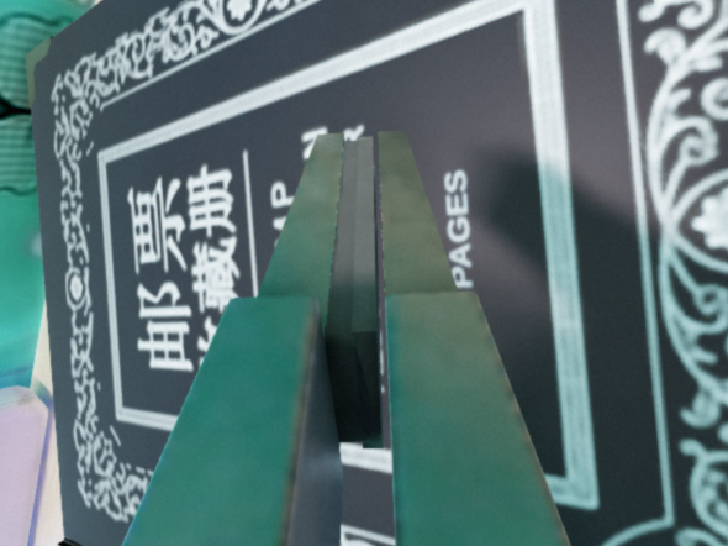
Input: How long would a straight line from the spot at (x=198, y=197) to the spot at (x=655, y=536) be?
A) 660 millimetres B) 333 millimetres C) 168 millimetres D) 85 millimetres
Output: C
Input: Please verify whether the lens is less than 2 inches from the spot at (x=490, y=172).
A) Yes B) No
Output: B
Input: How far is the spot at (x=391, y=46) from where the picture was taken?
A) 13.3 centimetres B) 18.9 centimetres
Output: A
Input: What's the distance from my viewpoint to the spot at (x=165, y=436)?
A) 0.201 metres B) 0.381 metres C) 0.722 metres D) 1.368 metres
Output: A
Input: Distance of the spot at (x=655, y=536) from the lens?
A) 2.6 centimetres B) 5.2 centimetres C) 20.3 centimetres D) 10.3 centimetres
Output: D
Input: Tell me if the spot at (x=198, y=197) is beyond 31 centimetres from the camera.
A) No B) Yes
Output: A
